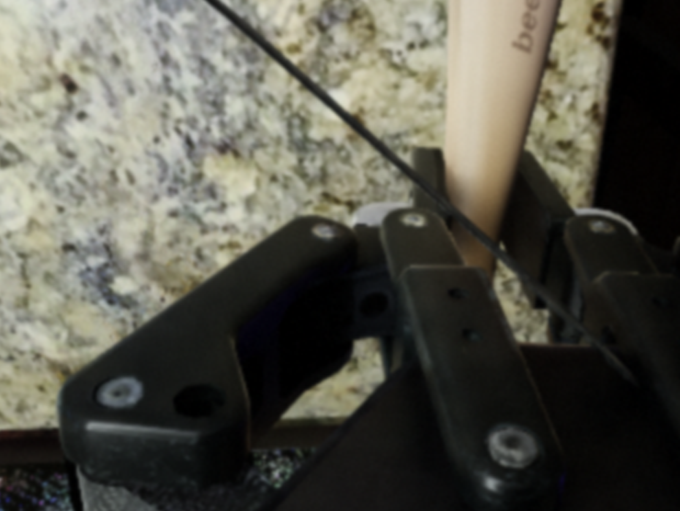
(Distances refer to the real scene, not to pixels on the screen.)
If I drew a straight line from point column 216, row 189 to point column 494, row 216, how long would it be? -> 22 cm.
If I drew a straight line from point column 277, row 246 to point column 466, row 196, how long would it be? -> 6 cm.
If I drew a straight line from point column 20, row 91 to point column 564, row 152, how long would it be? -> 27 cm.
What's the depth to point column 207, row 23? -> 30 cm.
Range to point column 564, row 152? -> 34 cm.
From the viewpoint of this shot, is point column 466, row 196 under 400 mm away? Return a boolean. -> True
